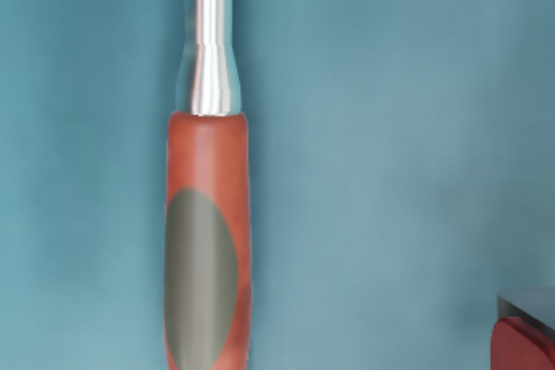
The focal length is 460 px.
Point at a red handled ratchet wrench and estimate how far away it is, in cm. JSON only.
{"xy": [212, 120], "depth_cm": 10.4}
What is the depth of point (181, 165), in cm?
10.7
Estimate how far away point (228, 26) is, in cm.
10.3
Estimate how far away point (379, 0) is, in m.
0.108
